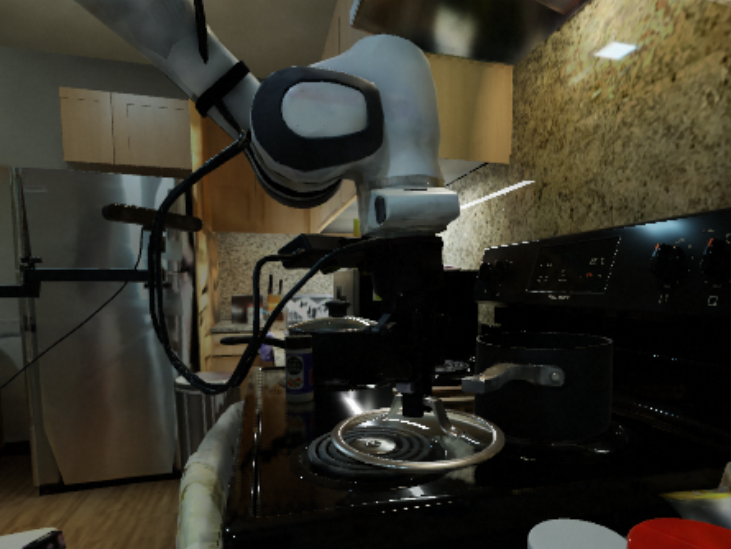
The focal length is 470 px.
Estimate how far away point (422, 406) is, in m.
0.465
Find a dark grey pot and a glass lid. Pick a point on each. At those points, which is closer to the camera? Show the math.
Dark grey pot: at (544, 377), depth ~ 53.0 cm
Glass lid: at (406, 447), depth ~ 42.6 cm
Depths: 42.6 < 53.0
Closer to the camera: glass lid
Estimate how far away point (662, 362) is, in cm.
66.8
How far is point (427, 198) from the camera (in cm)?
38.0
